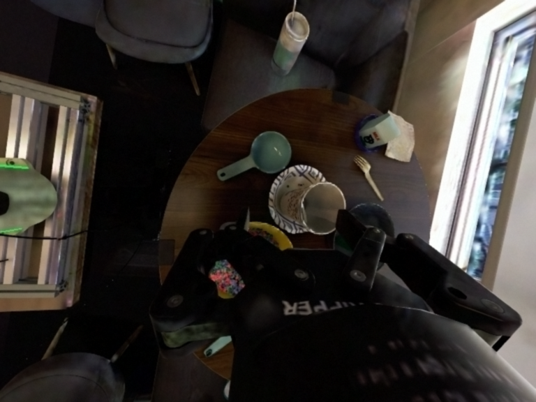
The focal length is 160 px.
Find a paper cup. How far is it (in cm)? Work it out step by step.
Location: (331, 195)
Edges: (310, 230), (332, 184)
Span in the image = sqrt((332 - 310)**2 + (230 - 184)**2) = 51 px
Actual span ~ 8.8 cm
Distance from the camera = focal length * actual span / span in the image = 160 * 8.8 / 51 = 27.6 cm
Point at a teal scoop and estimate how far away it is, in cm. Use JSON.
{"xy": [275, 149], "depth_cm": 35.6}
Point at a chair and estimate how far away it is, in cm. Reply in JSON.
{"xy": [53, 375], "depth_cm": 76.3}
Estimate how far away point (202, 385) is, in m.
1.091
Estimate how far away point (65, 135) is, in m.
0.423
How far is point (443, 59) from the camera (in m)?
0.903
